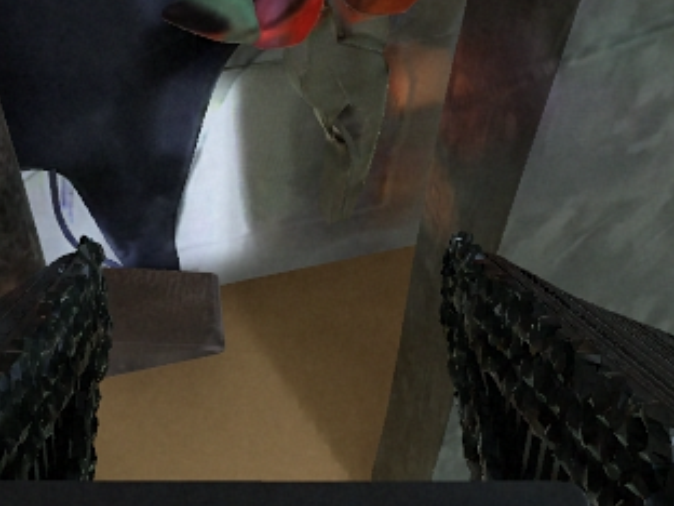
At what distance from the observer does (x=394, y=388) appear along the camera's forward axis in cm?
29.1

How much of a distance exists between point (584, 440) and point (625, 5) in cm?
8.9

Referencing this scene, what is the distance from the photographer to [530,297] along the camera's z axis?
13.0 centimetres

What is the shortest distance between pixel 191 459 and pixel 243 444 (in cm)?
1.6

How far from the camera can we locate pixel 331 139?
0.318 meters

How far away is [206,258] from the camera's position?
0.351 meters

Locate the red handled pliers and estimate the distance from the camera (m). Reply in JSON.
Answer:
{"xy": [364, 1], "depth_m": 0.270}

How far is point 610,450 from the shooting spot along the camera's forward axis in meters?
0.104

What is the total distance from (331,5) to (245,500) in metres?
0.216

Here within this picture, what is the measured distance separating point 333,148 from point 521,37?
0.133 meters

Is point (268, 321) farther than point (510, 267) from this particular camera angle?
Yes

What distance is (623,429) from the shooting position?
10.0cm

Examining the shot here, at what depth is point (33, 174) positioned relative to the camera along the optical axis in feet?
0.984

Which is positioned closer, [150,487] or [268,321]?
[150,487]

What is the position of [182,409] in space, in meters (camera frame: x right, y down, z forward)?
(-0.047, 0.047, 0.335)

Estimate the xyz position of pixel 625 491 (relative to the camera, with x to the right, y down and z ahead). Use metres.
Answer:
(0.025, 0.021, 0.100)

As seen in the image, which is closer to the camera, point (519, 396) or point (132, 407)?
point (519, 396)

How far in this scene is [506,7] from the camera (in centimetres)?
19.3
